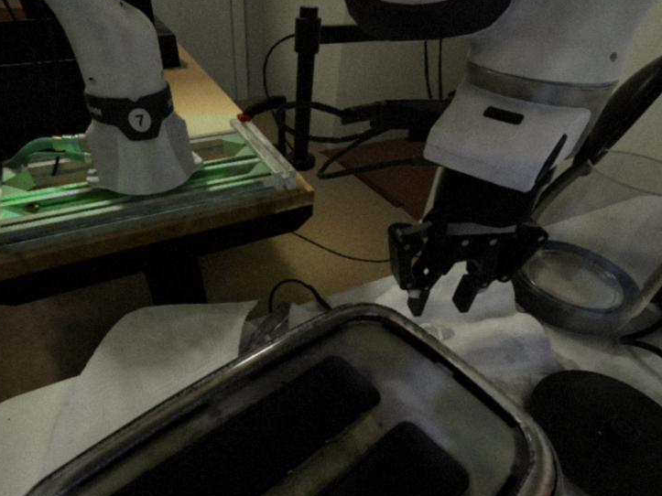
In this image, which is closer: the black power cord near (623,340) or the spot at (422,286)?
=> spot at (422,286)
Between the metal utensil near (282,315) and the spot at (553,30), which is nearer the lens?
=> spot at (553,30)
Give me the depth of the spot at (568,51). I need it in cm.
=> 22.3
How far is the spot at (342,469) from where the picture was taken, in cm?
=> 15.3
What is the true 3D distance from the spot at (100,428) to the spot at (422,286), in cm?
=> 31.7
